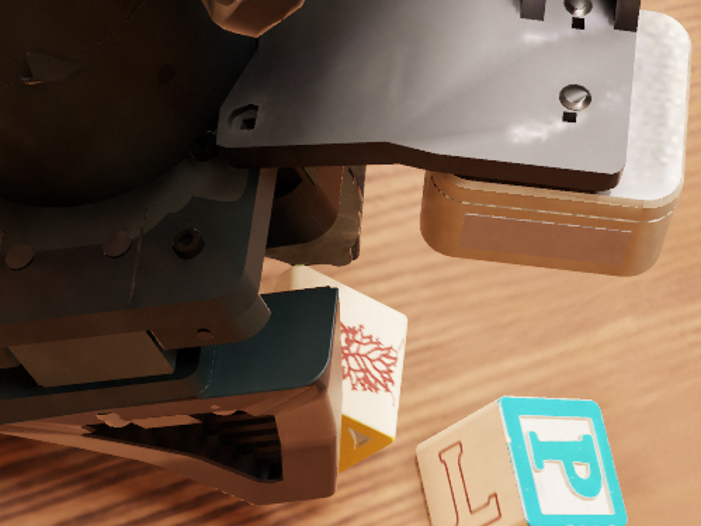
Could you check if the blue topped letter cube located at (x=552, y=495) is closer to the camera than 40 cm? Return JSON. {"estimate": false}
What's the distance from my viewpoint to the spot at (x=552, y=262)? In centimeters, please. Roughly is fine. Return JSON. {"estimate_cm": 45}
From the camera, how far is the spot at (x=575, y=235)? In centimeters, please. Roughly is fine. Return JSON. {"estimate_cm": 44}
Any idea how far the spot at (x=575, y=235) is from the spot at (x=396, y=49)? In centimeters, please. Roughly is fine. Return JSON. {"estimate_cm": 4}
checking depth order, the spot at (x=23, y=488) or the spot at (x=637, y=2) nearer the camera? Return JSON. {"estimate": "spot at (x=637, y=2)"}
How far would I have to move to get from the spot at (x=6, y=35) to the blue topped letter cube located at (x=552, y=495) in a straight line? In centimeters, please. Roughly is fine. Return JSON. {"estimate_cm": 20}
So how far away from us is the spot at (x=396, y=49) in this picture? In centimeters, please. Roughly is fine. Return JSON. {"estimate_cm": 44}
I'd like the distance from the camera to the spot at (x=6, y=35). In centimeters, please. Roughly is fine. Return JSON. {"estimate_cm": 41}
